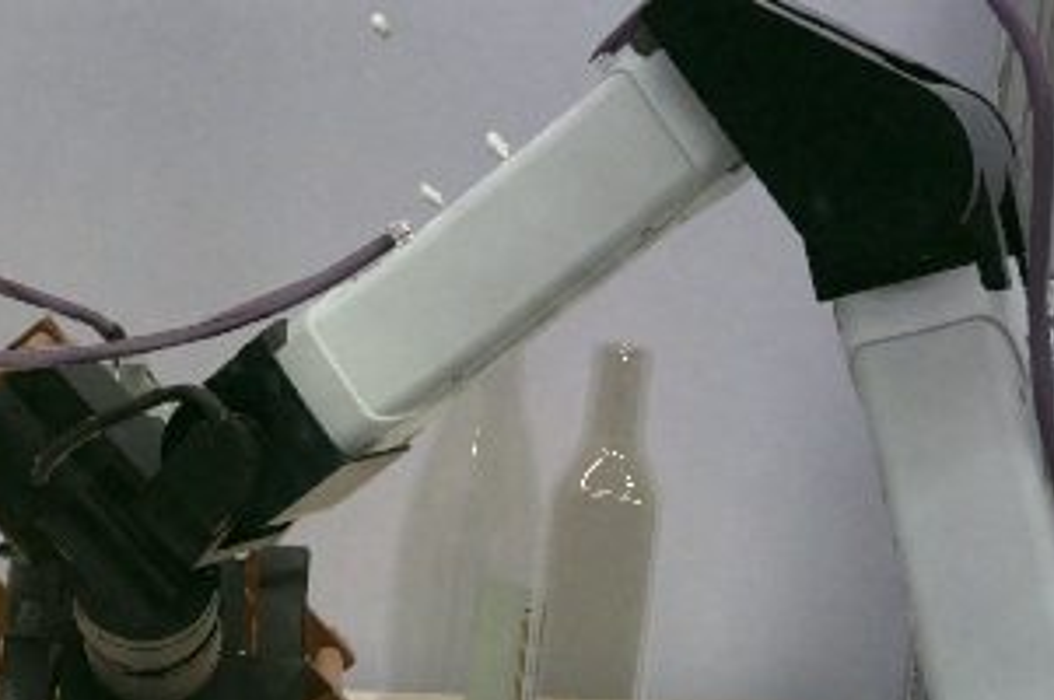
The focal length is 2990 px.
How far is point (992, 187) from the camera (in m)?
0.972
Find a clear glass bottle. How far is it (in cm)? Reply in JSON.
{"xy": [611, 477], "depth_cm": 137.1}
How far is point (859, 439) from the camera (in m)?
1.792
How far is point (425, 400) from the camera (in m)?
1.069
